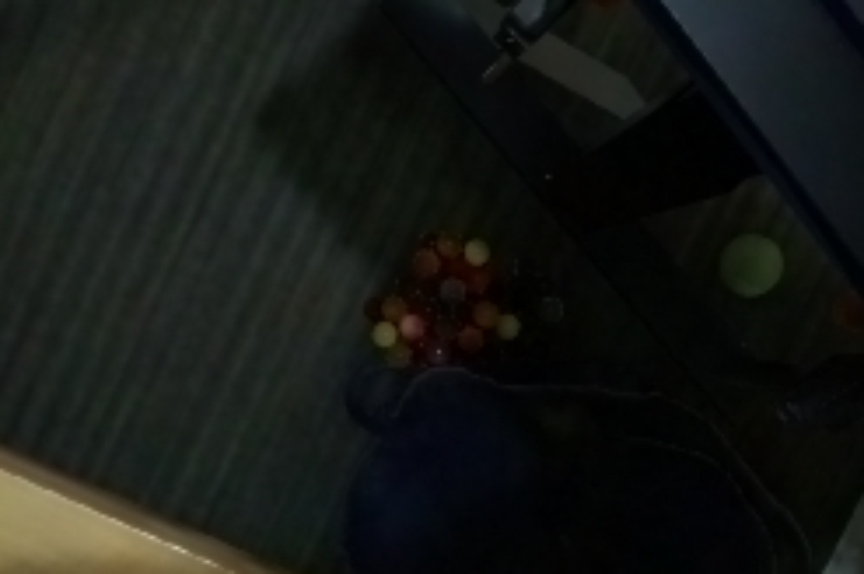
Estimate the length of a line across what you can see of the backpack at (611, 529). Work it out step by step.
Actual size: about 49.2 cm
Edge pixels: (339, 521), (803, 536)
Apparent size = sqrt((803 - 339)^2 + (536 - 521)^2) = 464 px
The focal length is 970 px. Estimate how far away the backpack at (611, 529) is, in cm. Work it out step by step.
Depth = focal length * actual size / apparent size = 970 * 49.2 / 464 = 102.9 cm
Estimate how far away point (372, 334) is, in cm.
106.3
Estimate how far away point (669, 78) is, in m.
1.085
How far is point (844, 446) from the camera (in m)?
1.144
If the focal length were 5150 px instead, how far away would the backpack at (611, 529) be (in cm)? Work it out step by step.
Depth = focal length * actual size / apparent size = 5150 * 49.2 / 464 = 546.1 cm
